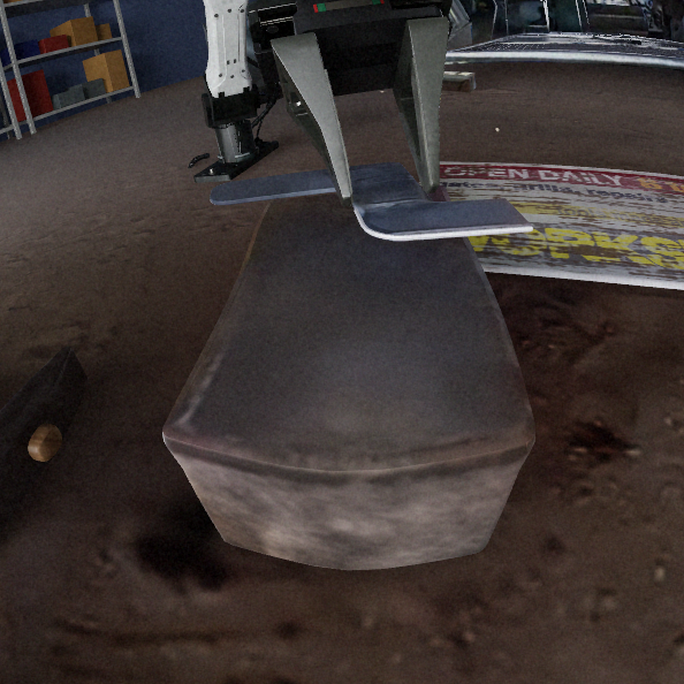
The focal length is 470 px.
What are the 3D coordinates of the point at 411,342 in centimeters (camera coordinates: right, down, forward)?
(2.7, 0.1, 17.9)

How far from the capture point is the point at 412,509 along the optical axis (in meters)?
0.154

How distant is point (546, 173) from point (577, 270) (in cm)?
25.2

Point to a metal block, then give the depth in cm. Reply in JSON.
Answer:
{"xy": [410, 433], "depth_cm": 14.3}

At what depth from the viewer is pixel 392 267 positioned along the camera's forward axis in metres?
0.227

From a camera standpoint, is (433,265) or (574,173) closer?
(433,265)

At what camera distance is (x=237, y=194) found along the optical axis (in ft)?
0.768

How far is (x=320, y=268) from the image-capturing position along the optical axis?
0.233 m

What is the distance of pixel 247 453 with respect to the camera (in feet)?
0.470

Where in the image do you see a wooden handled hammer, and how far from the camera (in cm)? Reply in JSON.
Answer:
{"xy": [33, 435], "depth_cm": 22.5}

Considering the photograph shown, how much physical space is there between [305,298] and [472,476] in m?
0.110

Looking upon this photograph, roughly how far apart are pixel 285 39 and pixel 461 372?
0.513ft

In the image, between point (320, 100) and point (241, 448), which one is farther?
point (320, 100)

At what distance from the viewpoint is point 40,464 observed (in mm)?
231

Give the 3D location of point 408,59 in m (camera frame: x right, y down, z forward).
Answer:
(0.037, -0.130, 0.191)

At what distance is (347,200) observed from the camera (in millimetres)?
205

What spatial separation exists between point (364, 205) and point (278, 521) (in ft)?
0.455

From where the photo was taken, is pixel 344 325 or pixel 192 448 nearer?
pixel 192 448

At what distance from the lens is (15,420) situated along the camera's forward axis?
8.74 inches
